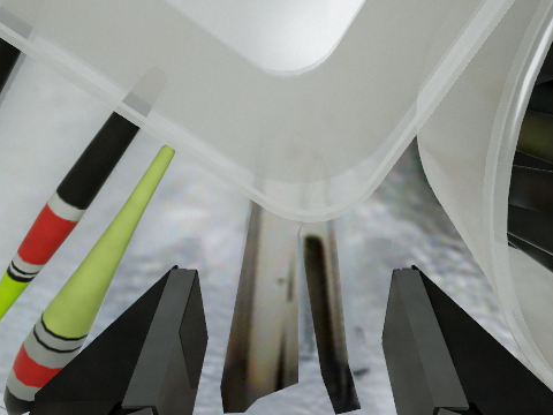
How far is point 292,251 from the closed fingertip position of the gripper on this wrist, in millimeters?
13

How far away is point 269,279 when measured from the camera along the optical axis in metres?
0.12

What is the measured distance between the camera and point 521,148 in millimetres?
81

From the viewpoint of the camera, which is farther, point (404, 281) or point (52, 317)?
point (52, 317)

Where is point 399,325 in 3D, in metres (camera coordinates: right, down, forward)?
(0.029, 0.028, 0.098)

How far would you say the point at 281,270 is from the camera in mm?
119

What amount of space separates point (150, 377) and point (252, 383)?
0.197 feet

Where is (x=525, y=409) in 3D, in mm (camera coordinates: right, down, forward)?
(44, 35, 73)

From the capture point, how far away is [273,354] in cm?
12.9

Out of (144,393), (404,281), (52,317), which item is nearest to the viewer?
(144,393)

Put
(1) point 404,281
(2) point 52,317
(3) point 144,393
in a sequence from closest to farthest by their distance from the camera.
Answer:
(3) point 144,393 < (1) point 404,281 < (2) point 52,317

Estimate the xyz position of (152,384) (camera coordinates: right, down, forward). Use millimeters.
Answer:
(-23, 32, 79)

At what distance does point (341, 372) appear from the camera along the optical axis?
130 mm

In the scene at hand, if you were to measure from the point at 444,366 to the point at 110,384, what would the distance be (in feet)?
0.21

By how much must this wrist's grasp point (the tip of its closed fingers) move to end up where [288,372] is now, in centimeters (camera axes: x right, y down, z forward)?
(-0.1, 2.6, 1.7)

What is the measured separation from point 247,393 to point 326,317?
0.04m

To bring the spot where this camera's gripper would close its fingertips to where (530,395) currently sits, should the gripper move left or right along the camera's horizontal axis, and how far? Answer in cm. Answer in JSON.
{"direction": "right", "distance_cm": 4.1}

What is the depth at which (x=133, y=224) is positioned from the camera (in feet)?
0.39

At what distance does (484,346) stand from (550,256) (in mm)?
24

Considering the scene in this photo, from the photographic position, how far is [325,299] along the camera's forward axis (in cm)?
12.2

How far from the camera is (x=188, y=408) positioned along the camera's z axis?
3.87 inches

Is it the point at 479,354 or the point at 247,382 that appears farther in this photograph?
the point at 247,382

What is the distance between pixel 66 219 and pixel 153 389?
0.06m

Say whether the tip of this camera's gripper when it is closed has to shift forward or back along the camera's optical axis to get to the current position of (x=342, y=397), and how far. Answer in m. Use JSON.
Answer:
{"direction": "forward", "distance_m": 0.020}

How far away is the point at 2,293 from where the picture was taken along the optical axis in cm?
13.0

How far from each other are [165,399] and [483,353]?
6.2cm
